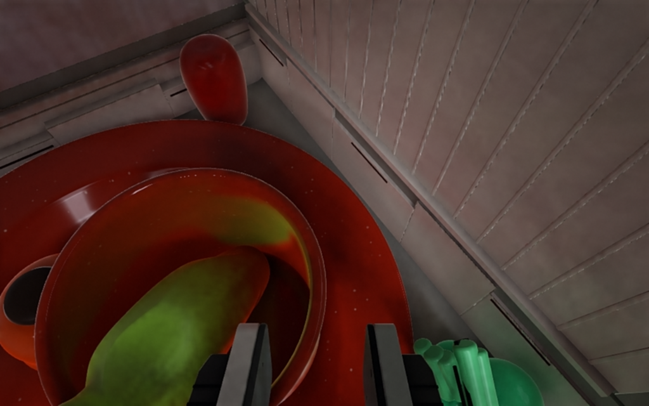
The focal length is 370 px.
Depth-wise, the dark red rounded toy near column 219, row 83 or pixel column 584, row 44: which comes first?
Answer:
pixel column 584, row 44
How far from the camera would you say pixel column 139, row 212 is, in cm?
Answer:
13.5 centimetres
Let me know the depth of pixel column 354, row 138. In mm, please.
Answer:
199 millimetres
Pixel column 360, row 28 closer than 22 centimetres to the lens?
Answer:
yes
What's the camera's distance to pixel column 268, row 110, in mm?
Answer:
267 millimetres
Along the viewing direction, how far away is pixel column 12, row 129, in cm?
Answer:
21.5 centimetres
